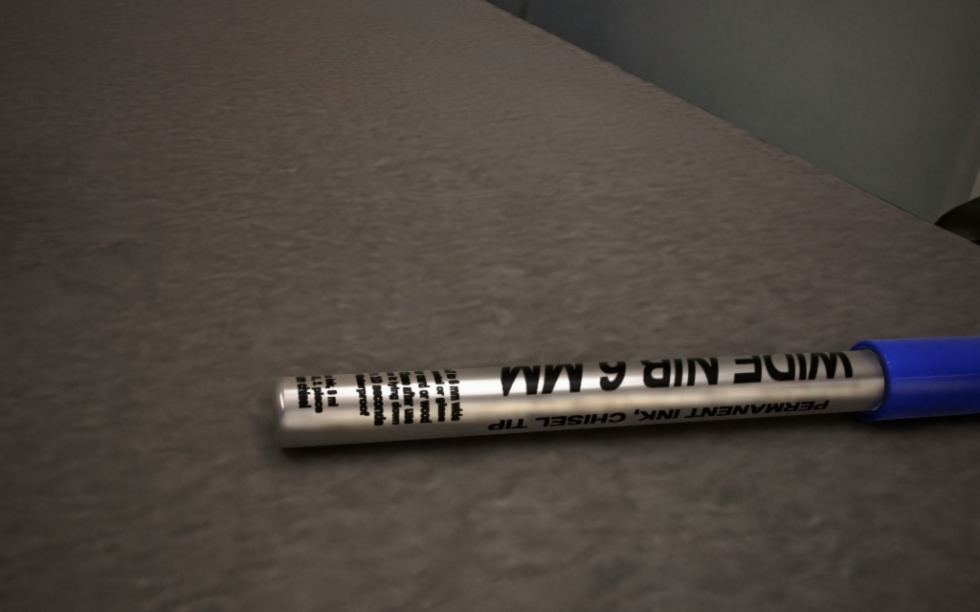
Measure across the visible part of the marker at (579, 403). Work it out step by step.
Real size: about 1.2 cm
Edge pixels: (577, 363), (581, 428)
Size in the image = sqrt((581 - 577)^2 + (428 - 363)^2) = 65 px
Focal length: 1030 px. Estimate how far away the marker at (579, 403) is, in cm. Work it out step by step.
Distance = focal length * real size / size in the image = 1030 * 1.2 / 65 = 19.0 cm
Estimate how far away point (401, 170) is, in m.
0.313
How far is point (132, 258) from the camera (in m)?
0.243
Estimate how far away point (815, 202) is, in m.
0.330
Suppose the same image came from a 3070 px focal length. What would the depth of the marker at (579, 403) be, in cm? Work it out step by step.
Distance = focal length * real size / size in the image = 3070 * 1.2 / 65 = 56.7 cm
